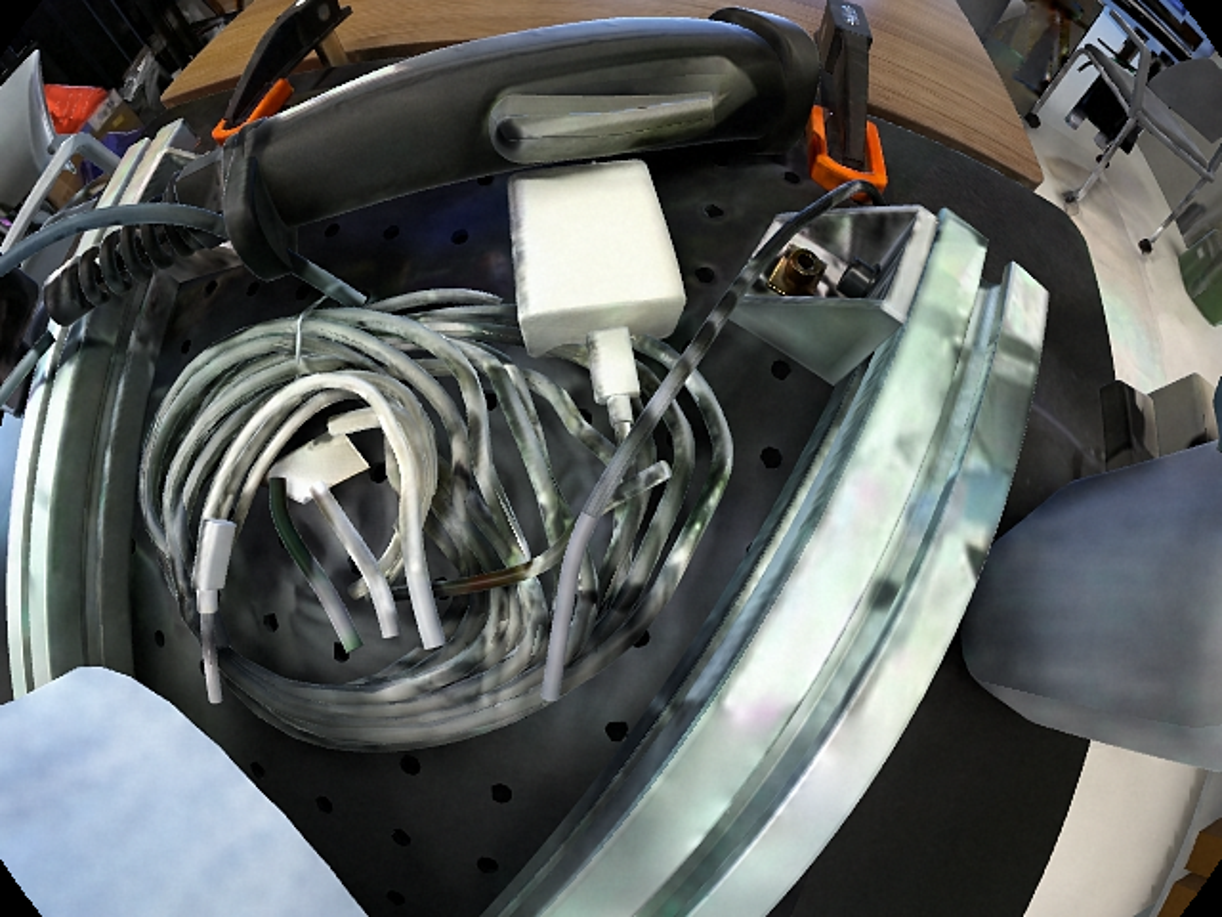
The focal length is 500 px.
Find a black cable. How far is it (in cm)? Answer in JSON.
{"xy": [793, 226], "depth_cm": 10.4}
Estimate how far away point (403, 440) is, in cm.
10.9
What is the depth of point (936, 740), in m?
0.119
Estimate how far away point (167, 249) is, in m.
0.100
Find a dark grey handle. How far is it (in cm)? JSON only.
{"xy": [403, 151], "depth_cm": 9.8}
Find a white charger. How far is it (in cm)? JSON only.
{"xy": [573, 256], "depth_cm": 11.3}
